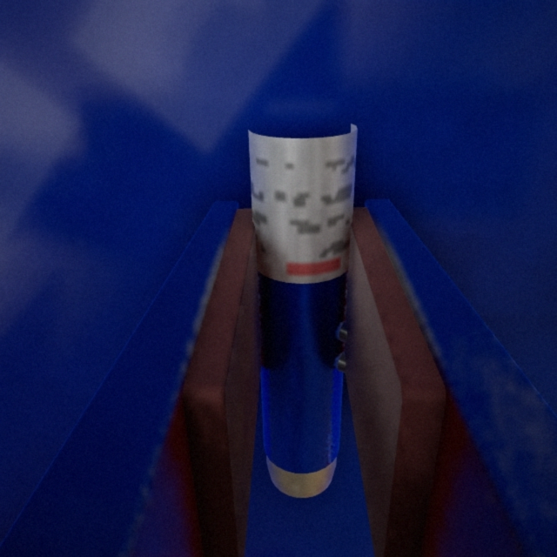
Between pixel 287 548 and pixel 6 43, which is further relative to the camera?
pixel 287 548

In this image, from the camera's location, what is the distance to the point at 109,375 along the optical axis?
1.40 inches

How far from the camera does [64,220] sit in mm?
86

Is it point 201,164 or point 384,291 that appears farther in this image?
point 201,164

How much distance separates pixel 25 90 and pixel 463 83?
0.068 metres

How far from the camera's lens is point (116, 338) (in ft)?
0.315

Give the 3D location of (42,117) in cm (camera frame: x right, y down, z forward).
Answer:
(-3.8, -2.6, 7.8)

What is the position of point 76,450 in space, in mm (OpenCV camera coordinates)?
(-12, 10, 29)

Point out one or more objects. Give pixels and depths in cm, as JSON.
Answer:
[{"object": "blue pen light", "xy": [305, 197], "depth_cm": 5.9}]

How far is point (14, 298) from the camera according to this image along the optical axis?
9.3cm

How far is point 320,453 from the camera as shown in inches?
3.10

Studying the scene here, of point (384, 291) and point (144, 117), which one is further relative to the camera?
point (144, 117)

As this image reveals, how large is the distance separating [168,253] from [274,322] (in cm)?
2.9

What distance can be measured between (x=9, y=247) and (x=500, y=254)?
0.288ft

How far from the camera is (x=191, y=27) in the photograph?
7.2cm

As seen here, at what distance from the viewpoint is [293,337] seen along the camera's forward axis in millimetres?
68

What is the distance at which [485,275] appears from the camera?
0.088 meters

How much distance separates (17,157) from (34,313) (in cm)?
3.0
